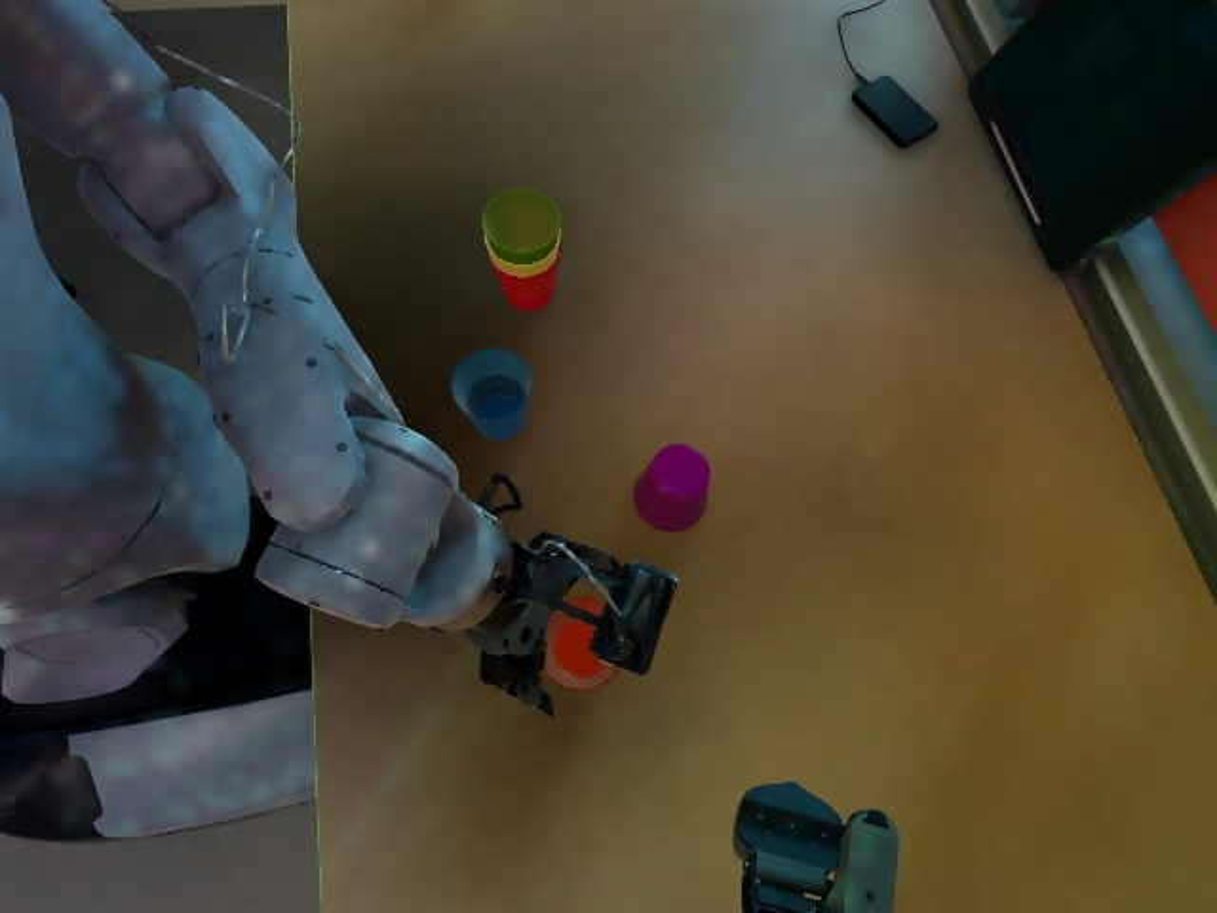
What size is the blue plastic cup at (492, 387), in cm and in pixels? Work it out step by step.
Real span ≈ 8.8 cm
Edge pixels: (465, 359), (526, 421)
Apparent span = √((526 − 465)² + (421 − 359)²) = 87 px
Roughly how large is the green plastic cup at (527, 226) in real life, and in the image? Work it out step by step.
Real span ≈ 7.7 cm
Edge pixels: (482, 226), (558, 226)
Apparent span = 558 − 482 = 76 px
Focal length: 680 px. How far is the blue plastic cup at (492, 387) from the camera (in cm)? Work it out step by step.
Depth = focal length × real span ÷ apparent span = 680 × 8.8 ÷ 87 = 68.8 cm
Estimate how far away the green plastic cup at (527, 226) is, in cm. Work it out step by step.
Depth = focal length × real span ÷ apparent span = 680 × 7.7 ÷ 76 = 68.9 cm
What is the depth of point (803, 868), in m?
0.372
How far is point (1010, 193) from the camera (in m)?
0.873
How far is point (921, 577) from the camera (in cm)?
69.8
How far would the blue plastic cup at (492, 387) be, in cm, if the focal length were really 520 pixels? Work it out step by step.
Depth = focal length × real span ÷ apparent span = 520 × 8.8 ÷ 87 = 52.6 cm
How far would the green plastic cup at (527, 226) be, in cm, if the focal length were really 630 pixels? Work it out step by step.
Depth = focal length × real span ÷ apparent span = 630 × 7.7 ÷ 76 = 63.8 cm
